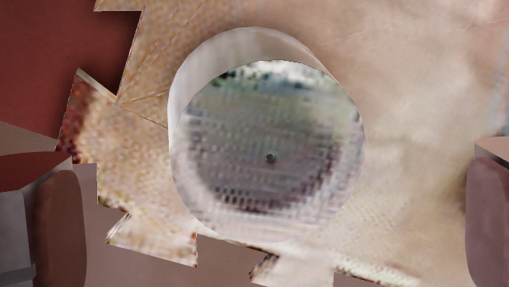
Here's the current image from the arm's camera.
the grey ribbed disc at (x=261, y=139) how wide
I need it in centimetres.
about 6.6 centimeters
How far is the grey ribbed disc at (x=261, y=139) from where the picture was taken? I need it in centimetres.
about 20.4 centimeters
